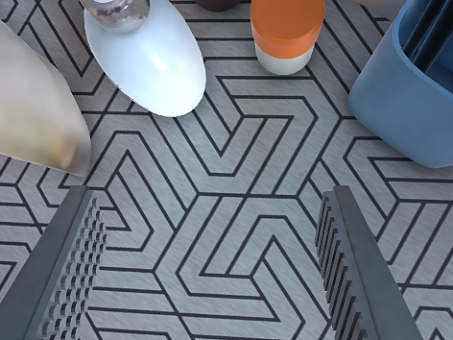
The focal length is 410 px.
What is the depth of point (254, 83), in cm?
26.1
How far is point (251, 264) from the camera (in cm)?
25.2
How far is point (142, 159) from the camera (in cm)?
26.4
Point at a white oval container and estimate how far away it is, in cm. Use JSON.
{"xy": [154, 57], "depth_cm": 19.4}
